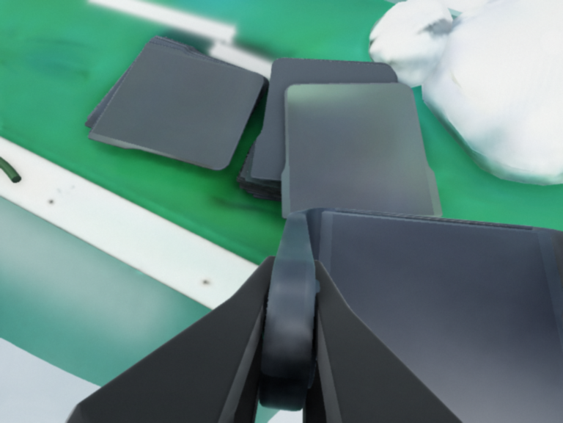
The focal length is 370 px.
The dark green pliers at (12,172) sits 370 mm from the camera.
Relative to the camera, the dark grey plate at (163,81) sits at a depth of 399 mm.
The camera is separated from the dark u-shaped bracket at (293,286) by 85 mm.
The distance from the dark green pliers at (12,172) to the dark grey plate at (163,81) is 176 mm.
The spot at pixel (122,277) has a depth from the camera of 337 mm.
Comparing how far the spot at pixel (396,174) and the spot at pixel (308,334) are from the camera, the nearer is the spot at pixel (308,334).
